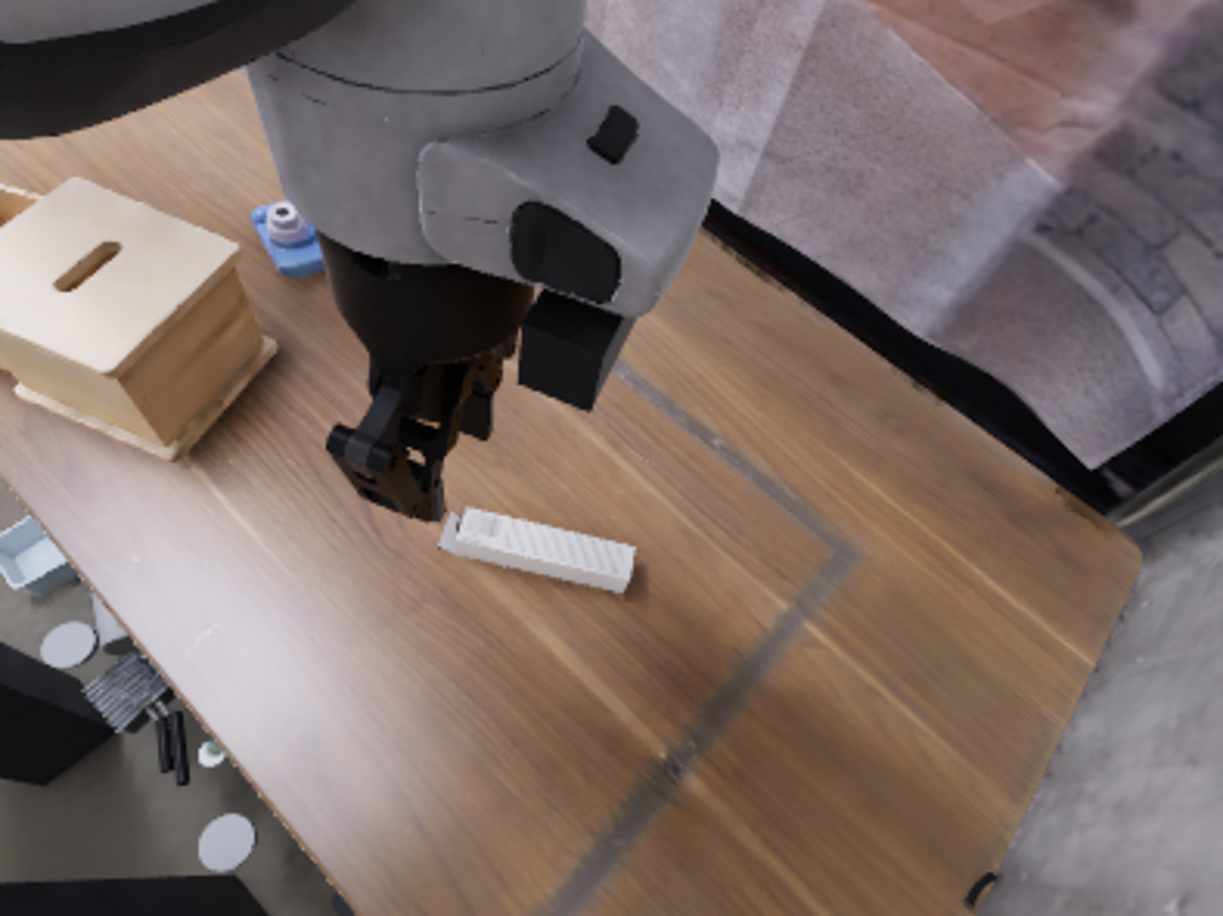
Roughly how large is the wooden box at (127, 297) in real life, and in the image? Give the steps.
Real size ~ 21.0 cm
Edges: (22, 400), (201, 227)
Size in the image = sqrt((201 - 22)**2 + (400 - 227)**2) = 249 px
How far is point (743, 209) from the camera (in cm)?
66.2
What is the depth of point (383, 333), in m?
0.215
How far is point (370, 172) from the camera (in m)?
0.156
